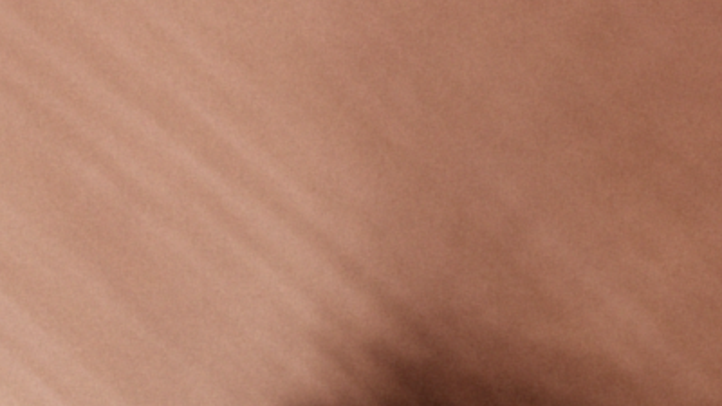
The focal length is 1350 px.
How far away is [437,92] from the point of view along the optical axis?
12.7cm

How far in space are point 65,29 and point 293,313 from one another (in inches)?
1.54

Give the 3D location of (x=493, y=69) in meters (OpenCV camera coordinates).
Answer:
(0.012, -0.012, 0.124)

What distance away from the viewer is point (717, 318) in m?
0.13

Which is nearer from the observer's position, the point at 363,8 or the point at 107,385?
the point at 363,8

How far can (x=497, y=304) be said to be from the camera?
0.14m

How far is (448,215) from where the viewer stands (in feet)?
0.44

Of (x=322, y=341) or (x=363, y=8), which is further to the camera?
(x=322, y=341)

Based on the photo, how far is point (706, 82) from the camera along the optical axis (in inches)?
4.54

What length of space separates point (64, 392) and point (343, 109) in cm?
6.6

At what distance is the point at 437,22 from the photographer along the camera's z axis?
0.405 feet

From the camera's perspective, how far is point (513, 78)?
0.12m

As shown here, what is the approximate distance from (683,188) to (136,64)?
5.8 cm

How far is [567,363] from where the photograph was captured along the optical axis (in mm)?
138

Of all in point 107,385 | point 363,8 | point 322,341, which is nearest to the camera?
point 363,8

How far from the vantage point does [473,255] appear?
136mm

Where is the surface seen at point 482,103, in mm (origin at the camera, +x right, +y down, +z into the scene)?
(11, -9, 126)

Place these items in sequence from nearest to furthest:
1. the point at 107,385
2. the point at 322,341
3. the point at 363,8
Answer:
the point at 363,8
the point at 322,341
the point at 107,385

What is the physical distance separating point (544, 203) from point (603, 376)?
0.02m

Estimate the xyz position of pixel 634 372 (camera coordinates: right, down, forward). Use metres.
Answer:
(0.027, 0.017, 0.135)

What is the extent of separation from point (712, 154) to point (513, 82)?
19mm
